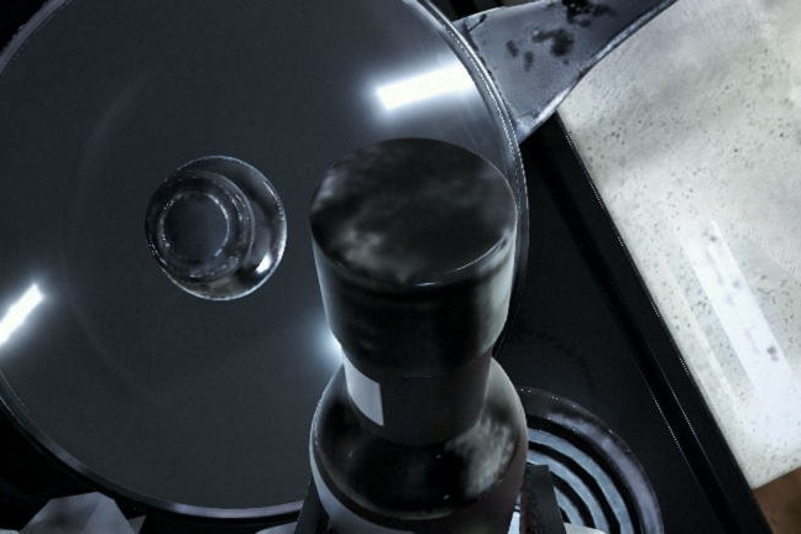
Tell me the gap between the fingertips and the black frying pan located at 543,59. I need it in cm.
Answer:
20.6 centimetres
